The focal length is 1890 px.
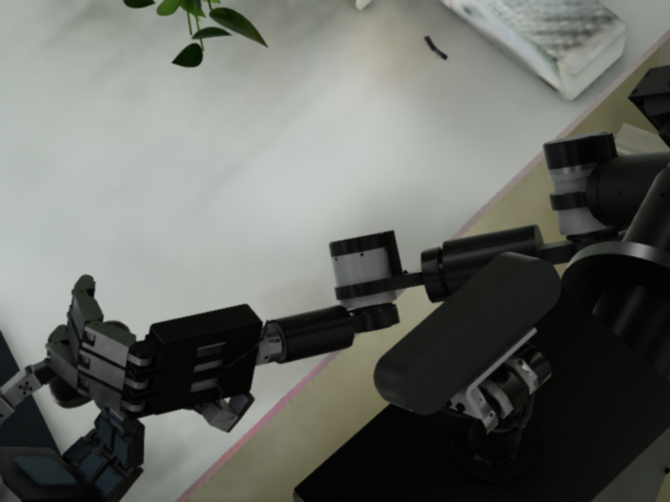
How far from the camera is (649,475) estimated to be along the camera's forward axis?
1.616 meters

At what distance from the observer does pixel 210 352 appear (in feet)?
6.714

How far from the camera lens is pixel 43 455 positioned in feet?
6.966

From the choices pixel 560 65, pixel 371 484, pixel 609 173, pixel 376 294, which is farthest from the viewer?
pixel 560 65

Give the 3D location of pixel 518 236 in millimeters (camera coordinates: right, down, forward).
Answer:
(203, -16, 2095)

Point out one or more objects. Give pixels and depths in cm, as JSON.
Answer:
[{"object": "potted plant", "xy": [227, 16], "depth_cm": 233.7}]

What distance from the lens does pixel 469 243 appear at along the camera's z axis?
6.926ft

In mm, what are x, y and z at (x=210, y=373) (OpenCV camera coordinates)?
(-134, 133, 2047)

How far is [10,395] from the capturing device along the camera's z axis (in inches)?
81.89

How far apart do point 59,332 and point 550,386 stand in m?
0.720

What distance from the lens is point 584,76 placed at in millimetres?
2448

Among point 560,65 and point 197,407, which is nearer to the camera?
point 197,407

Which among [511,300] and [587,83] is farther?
[587,83]

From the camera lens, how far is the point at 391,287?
7.007 feet

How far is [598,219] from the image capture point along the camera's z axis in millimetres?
2032

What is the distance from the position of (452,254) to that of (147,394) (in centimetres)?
37.5

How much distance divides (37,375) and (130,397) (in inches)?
5.41

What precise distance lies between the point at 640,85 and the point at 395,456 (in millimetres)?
502
